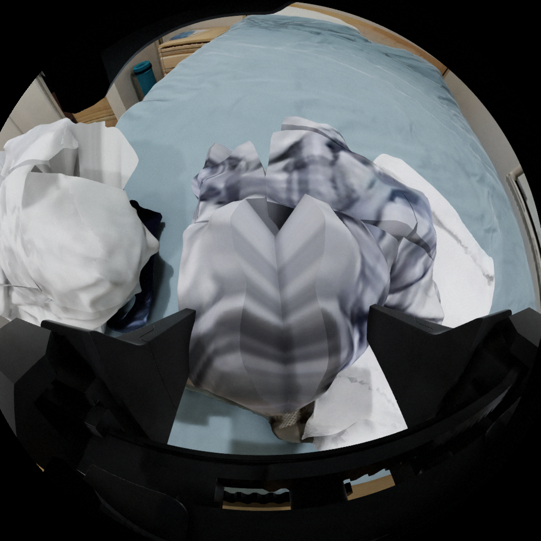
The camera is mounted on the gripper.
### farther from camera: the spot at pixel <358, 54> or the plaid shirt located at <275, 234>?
the spot at pixel <358, 54>

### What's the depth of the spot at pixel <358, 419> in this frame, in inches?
6 inches

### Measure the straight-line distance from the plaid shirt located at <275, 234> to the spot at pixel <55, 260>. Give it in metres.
0.15 metres

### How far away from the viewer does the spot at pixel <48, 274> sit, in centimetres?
9 centimetres

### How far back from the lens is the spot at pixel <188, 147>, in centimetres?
28 centimetres

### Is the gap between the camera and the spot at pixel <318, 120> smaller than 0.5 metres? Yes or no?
yes

